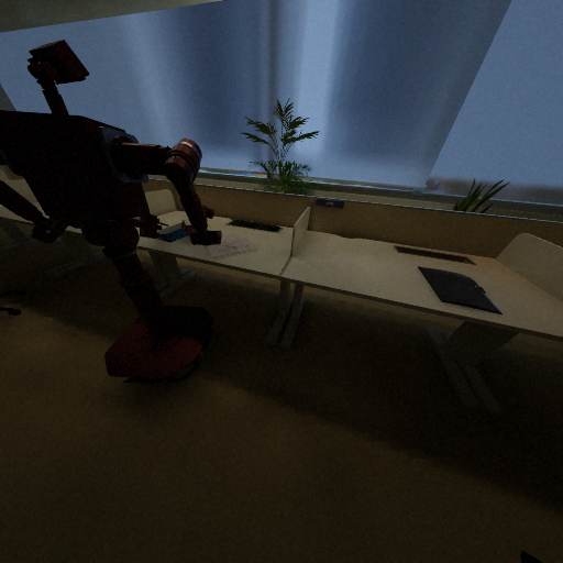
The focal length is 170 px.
What depth would a depth sensor at the camera report for the folder located at (465,290)?

Approx. 85.5 cm.

What depth would a depth sensor at the camera report for the spot at pixel (138,417)?

Approx. 98.5 cm.

What depth would a depth sensor at the camera report for the spot at pixel (185,146)?

Approx. 60.2 cm.

What depth would a depth sensor at the camera report for the spot at pixel (247,357)?

Approx. 131.2 cm.

What depth would a depth sensor at the camera report for the spot at pixel (327,250)?

Approx. 120.9 cm.

What depth would a depth sensor at the camera report for the spot at pixel (198,533)?

Approx. 69.4 cm.

What's the length of the vector from the folder located at (465,290) to the spot at pixel (280,448)?

Approx. 124.4 cm.

